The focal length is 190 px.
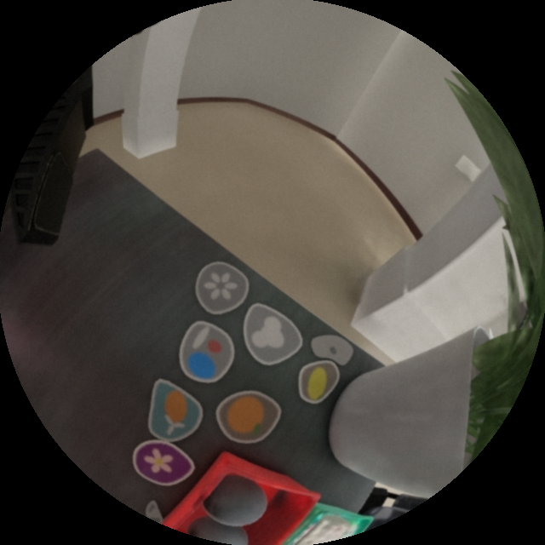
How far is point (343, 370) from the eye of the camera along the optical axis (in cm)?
20.7

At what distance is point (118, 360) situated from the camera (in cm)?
13.4

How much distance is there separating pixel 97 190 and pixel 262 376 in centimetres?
42.6

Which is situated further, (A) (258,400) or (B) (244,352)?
(B) (244,352)

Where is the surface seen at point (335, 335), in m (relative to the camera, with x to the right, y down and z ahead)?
(0.082, 0.082, 0.231)

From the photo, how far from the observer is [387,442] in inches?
3.18

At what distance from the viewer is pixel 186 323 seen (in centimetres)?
18.3

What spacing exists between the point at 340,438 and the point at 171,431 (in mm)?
166

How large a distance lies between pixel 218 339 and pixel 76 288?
20.1 cm

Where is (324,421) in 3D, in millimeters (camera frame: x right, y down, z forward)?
(60, 171, 164)

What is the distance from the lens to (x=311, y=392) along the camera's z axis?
18.0 cm

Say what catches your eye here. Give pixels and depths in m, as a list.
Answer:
- rounded sticker (318, 376): 0.193 m
- round sticker (243, 424): 0.143 m

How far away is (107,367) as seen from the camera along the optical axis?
4.92 inches

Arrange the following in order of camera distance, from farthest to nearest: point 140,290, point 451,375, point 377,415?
point 140,290 > point 377,415 > point 451,375

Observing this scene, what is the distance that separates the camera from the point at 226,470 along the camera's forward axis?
7.9cm

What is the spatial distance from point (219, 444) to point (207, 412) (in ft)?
0.122

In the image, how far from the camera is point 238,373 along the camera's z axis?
0.568ft

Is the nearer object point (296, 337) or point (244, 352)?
point (244, 352)
